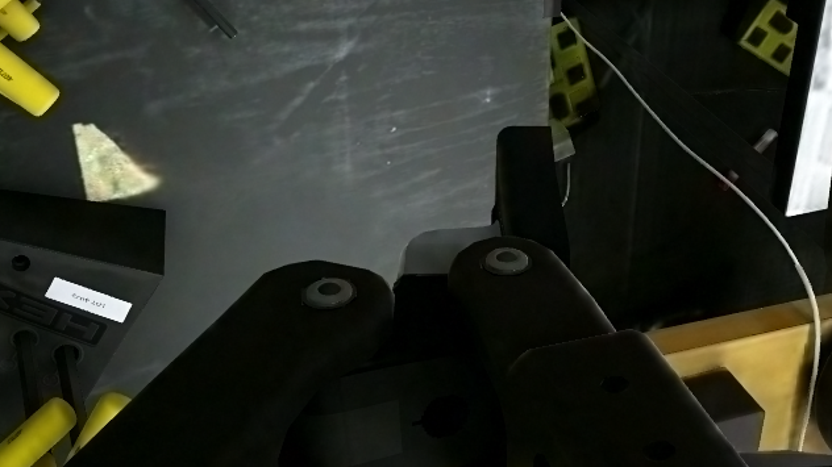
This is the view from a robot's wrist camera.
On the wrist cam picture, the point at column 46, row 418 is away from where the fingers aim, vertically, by 24 centimetres down.
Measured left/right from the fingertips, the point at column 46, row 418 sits 21 centimetres left.
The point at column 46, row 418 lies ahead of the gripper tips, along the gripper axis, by 29 centimetres.
